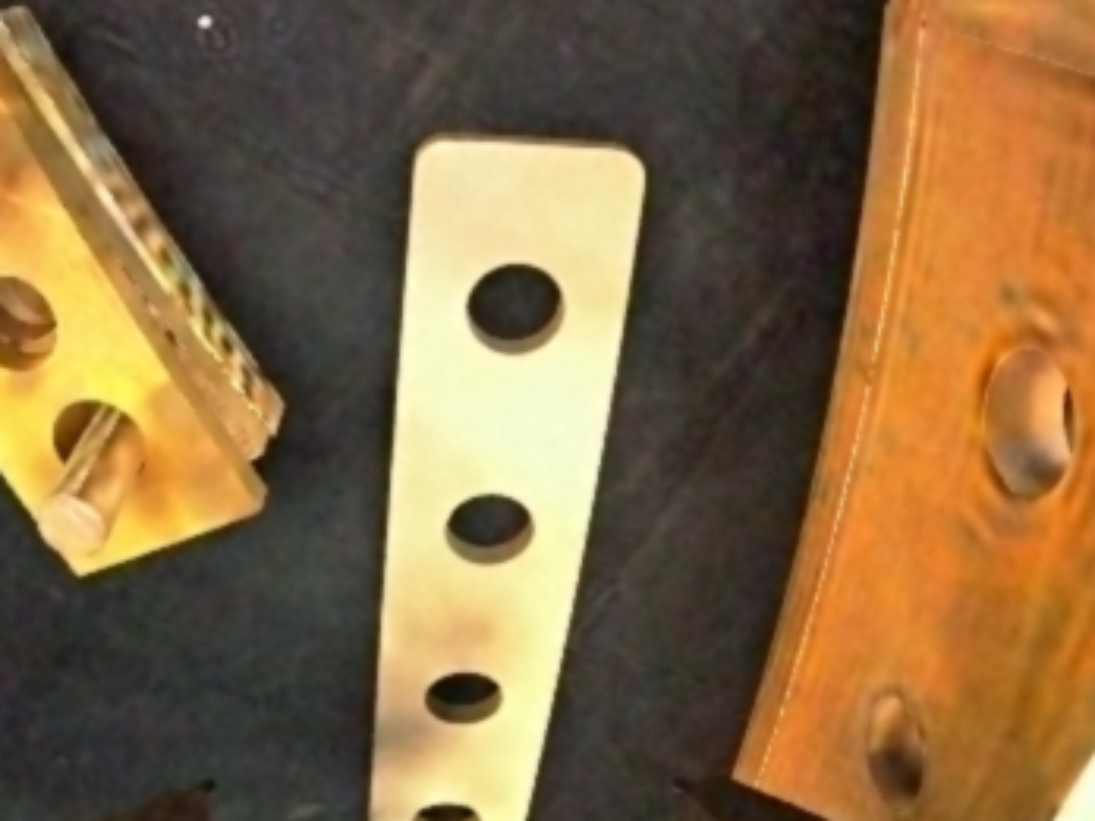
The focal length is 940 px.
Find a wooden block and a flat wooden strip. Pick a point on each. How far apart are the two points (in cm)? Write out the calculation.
Wooden block: pixel (7, 413), depth: about 10.8 cm
Flat wooden strip: pixel (476, 410), depth: about 12.6 cm
Offset in the image plane: about 5.9 cm
Depth offset = 12.6 - 10.8 = 1.8 cm
Total distance = sqrt(offset in the image plane^2 + depth offset^2) = sqrt(5.9^2 + 1.8^2) = 6.2 cm
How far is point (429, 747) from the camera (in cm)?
15.1
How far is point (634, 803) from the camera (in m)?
0.17
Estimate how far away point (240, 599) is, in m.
0.14
